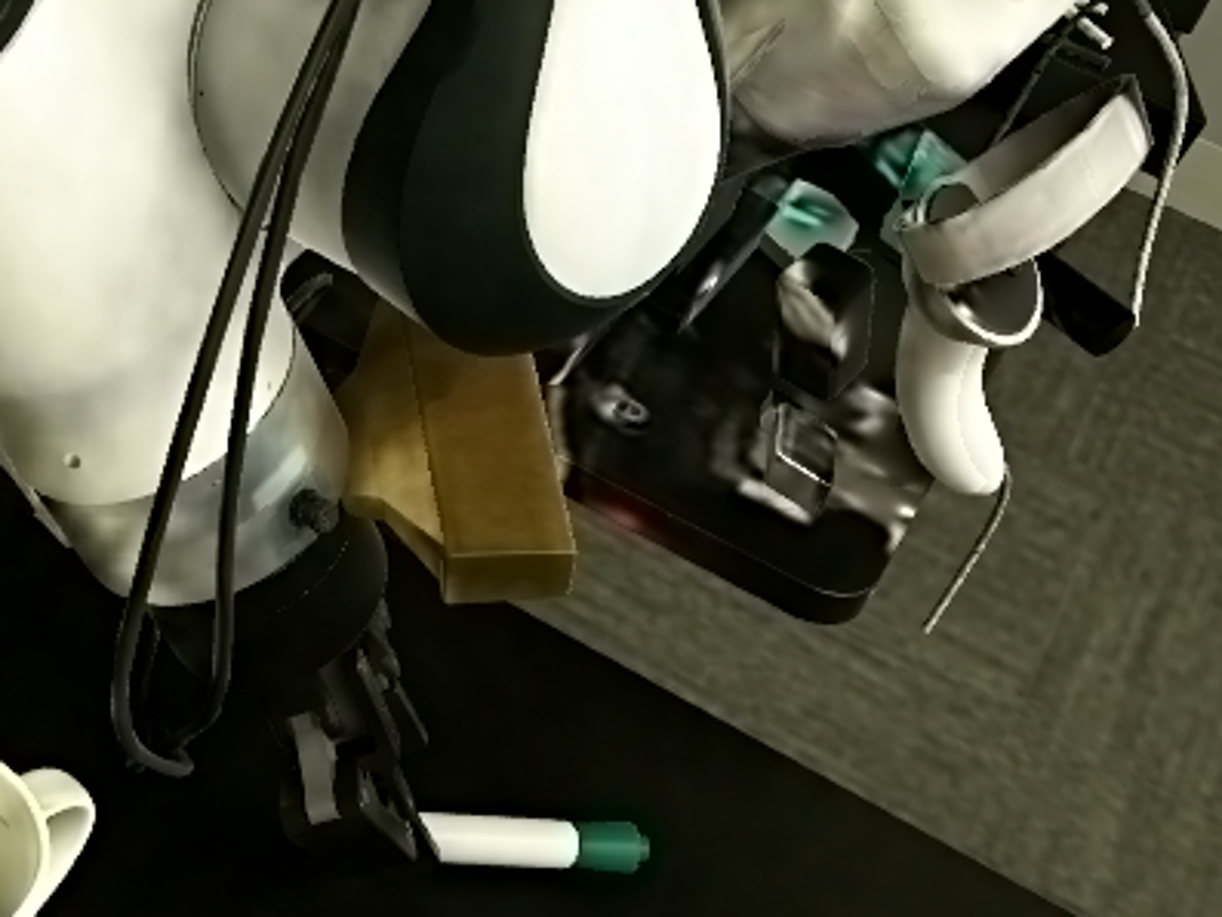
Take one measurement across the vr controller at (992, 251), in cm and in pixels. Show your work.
Physical span ≈ 14.3 cm
Opposite edges: (908, 439), (1059, 104)
Span in the image = √((1059 − 908)² + (439 − 104)²) = 367 px
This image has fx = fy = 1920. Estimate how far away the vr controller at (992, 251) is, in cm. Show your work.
Distance from the camera = focal length × physical span / span in the image = 1920 × 14.3 / 367 = 74.8 cm
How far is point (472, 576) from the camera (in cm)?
52.1
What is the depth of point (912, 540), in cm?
200.4
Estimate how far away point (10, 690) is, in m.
0.72
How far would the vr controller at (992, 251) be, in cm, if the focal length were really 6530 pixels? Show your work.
Distance from the camera = focal length × physical span / span in the image = 6530 × 14.3 / 367 = 254.4 cm
